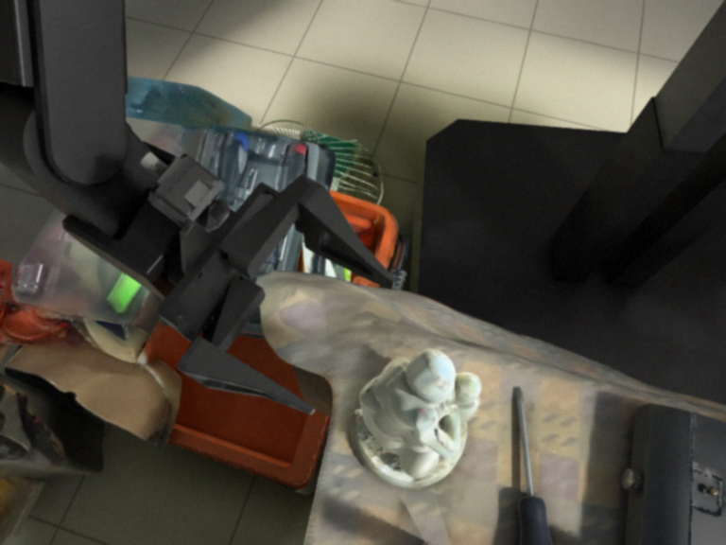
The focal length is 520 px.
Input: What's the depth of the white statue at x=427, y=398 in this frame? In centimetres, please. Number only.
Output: 23.6
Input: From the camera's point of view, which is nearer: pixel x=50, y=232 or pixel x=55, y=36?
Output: pixel x=55, y=36
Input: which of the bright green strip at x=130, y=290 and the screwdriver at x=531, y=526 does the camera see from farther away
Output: bright green strip
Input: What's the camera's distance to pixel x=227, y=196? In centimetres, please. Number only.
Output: 67.5
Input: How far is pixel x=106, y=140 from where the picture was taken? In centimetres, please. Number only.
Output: 28.5
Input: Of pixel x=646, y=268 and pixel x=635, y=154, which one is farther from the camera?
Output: pixel x=646, y=268
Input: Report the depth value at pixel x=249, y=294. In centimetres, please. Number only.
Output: 34.2
